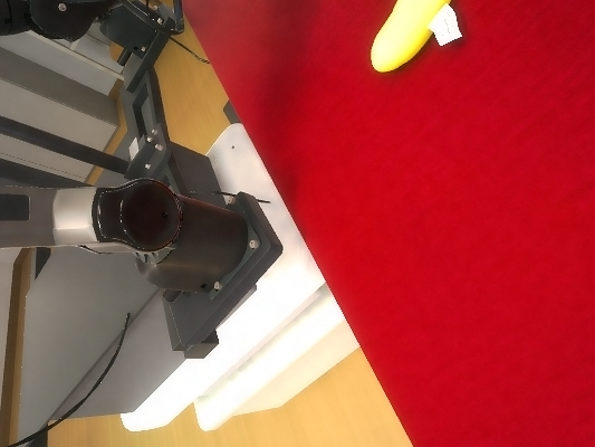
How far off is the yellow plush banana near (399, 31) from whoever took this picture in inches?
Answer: about 14.8 inches
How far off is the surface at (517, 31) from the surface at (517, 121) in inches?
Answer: about 3.3 inches
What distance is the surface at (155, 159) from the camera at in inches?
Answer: about 25.8 inches
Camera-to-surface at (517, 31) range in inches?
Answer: about 13.3 inches
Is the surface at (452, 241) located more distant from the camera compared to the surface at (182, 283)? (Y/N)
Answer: N
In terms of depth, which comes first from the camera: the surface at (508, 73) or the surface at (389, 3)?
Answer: the surface at (508, 73)
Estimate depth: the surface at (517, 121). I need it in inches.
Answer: about 12.6 inches
